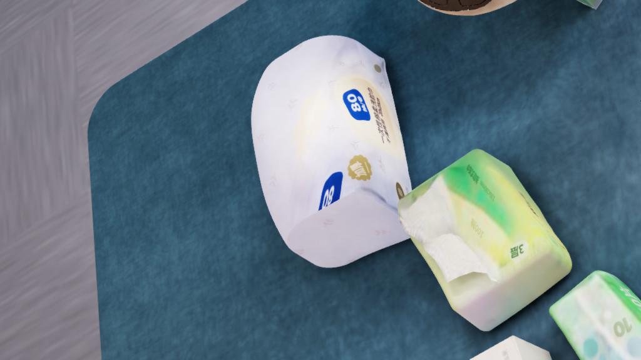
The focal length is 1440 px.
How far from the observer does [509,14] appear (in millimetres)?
1355

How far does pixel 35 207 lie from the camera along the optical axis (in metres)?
2.95

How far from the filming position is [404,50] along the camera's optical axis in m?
1.42

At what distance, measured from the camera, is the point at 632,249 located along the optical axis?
1178 mm

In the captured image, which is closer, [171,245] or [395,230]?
[395,230]

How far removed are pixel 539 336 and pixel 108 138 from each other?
0.64m

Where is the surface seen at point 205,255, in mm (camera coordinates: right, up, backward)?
(-118, -78, -1479)

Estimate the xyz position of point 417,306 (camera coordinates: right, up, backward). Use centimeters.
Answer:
(8.6, -11.3, -128.9)

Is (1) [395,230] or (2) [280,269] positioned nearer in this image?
(1) [395,230]

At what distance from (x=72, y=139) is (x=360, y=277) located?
67.60 inches

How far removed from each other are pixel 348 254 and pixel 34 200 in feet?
5.68

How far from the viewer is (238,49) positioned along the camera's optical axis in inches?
61.87

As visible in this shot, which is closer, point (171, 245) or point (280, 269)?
point (280, 269)

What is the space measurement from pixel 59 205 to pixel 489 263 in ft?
6.03

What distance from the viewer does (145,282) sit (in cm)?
151.7

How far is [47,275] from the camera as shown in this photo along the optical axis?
2.84 metres

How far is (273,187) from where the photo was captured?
51.55 inches
